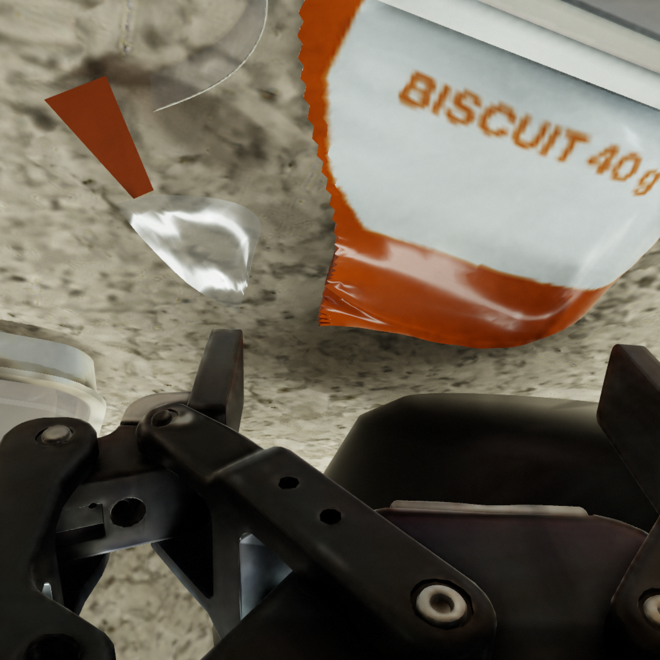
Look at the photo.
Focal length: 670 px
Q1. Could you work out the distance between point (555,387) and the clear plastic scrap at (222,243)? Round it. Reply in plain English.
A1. I get 0.22 metres.

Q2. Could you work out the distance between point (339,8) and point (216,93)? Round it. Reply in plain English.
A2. I get 0.05 metres.

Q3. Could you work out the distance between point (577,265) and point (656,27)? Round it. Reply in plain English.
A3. I get 0.06 metres.

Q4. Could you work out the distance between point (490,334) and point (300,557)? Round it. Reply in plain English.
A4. I get 0.11 metres.

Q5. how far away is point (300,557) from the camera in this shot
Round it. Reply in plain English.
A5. 0.08 metres, roughly.

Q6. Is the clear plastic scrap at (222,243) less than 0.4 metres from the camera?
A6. yes

